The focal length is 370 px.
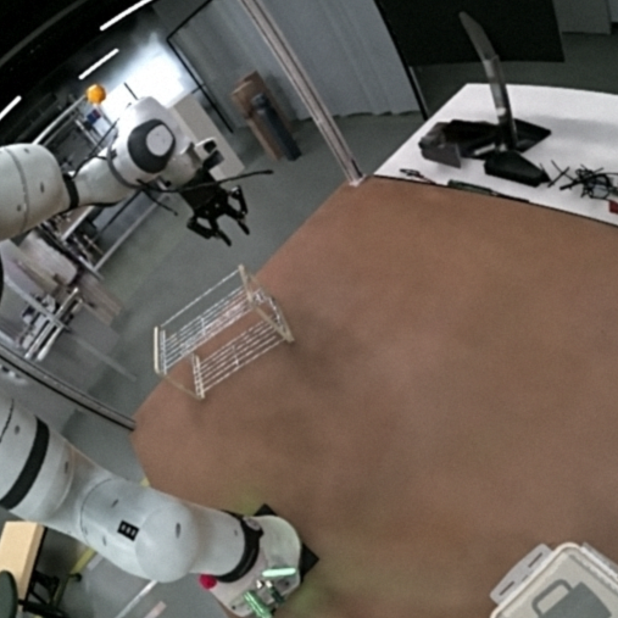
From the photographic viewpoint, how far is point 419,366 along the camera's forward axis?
0.706m

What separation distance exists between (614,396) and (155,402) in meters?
1.154

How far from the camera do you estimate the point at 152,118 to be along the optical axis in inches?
20.84

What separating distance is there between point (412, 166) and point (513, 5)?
2.070 ft

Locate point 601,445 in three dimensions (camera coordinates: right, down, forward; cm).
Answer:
(47.2, 23.0, 43.4)

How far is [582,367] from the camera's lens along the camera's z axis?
524mm

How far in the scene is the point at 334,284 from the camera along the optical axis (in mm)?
965

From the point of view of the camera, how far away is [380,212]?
1.053 m

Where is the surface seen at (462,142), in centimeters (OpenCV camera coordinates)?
(47.1, -51.1, 97.5)

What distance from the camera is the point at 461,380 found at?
0.642m

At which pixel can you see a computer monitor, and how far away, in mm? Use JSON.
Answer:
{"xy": [479, 26], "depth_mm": 692}

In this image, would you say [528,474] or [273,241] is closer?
[528,474]

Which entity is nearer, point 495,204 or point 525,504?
point 525,504

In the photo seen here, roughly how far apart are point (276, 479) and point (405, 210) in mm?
788

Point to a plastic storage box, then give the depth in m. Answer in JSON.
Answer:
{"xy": [545, 617], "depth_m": 0.255}

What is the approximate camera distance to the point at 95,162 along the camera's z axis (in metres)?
0.516

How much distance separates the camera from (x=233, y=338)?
1.034m

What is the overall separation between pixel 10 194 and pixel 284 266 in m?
0.871

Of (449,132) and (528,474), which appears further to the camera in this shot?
(449,132)
